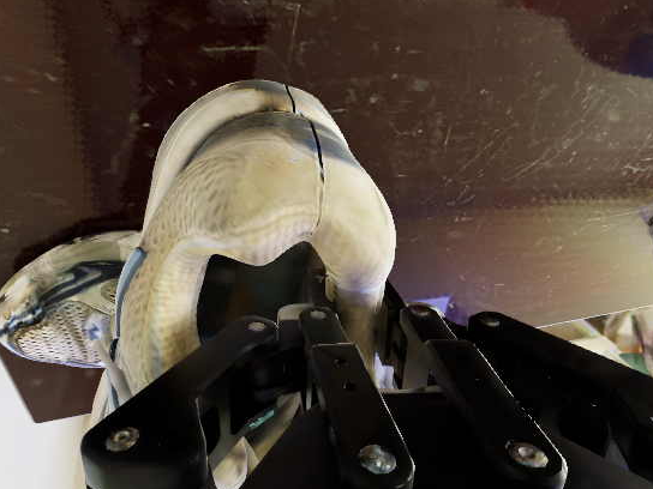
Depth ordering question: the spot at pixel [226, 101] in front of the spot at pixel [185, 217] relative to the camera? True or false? False
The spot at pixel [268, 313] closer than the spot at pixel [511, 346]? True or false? False
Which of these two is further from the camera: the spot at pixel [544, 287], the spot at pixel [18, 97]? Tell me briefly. The spot at pixel [544, 287] is further.
